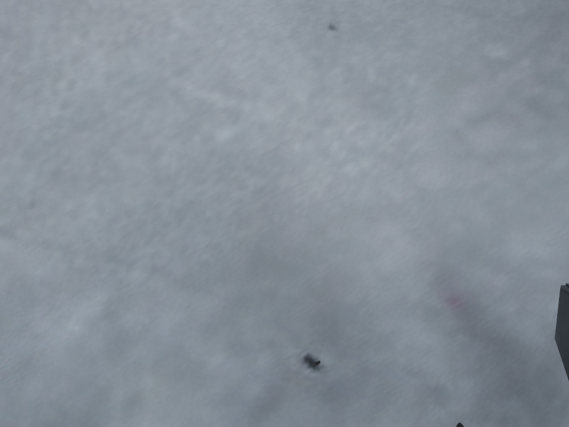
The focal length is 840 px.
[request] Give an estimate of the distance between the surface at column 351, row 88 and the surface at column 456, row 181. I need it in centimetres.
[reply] Approx. 5 centimetres.
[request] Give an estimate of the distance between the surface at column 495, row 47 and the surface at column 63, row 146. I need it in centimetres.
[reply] Approx. 15 centimetres.
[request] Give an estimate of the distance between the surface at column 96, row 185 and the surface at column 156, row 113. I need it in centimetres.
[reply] Approx. 3 centimetres.
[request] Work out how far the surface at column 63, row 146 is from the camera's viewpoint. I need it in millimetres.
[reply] Approx. 284 millimetres.
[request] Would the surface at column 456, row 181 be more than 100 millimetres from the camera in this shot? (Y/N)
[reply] Y.
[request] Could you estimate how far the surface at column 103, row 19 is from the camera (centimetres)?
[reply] Approx. 31 centimetres.
